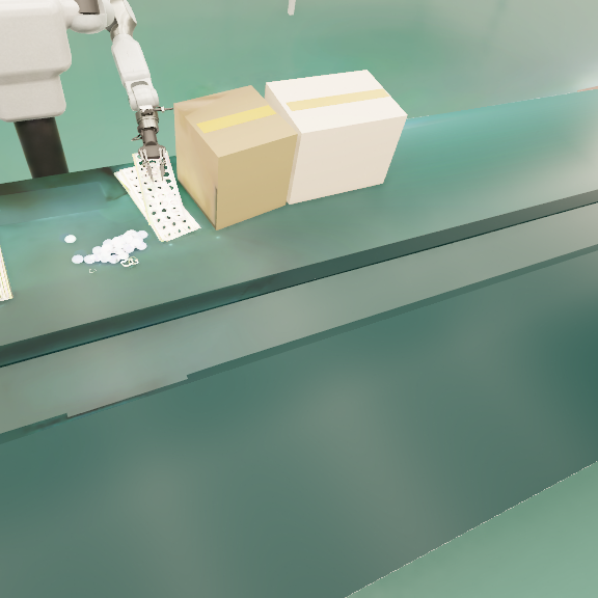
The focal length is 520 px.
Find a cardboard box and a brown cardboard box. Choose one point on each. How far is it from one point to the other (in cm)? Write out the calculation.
Cardboard box: pixel (345, 154), depth ≈ 177.0 cm
Brown cardboard box: pixel (229, 155), depth ≈ 150.0 cm
Gap in the image plane ≈ 35.9 cm
Depth gap = 177.0 - 150.0 = 27.0 cm
Distance = √(gap in the image plane² + depth gap²) = √(35.9² + 27.0²) = 44.9 cm
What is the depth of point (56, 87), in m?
1.639
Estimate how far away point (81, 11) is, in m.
1.515
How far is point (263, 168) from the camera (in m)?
1.628
